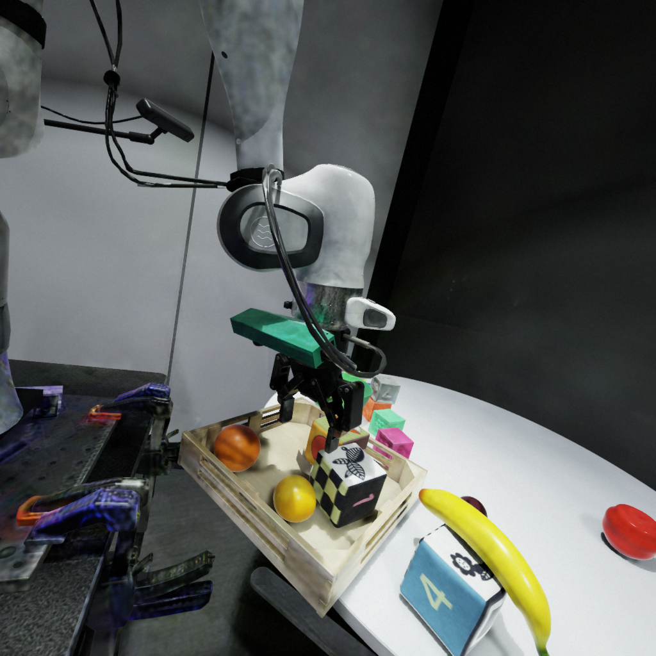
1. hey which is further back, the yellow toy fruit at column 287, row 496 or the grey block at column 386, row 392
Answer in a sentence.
Between the grey block at column 386, row 392 and the yellow toy fruit at column 287, row 496, the one that lies farther from the camera is the grey block.
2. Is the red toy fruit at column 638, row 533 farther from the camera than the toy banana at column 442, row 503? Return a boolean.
true
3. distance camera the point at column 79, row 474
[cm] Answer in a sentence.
The photo places the point at column 79, row 474 at a depth of 35.5 cm.
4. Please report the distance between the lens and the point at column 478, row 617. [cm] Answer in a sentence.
The point at column 478, row 617 lies at roughly 30.7 cm from the camera.
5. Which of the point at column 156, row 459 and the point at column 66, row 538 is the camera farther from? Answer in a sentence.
Between the point at column 156, row 459 and the point at column 66, row 538, the one lying at greater depth is the point at column 156, row 459.
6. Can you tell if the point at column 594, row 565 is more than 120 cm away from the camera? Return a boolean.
false
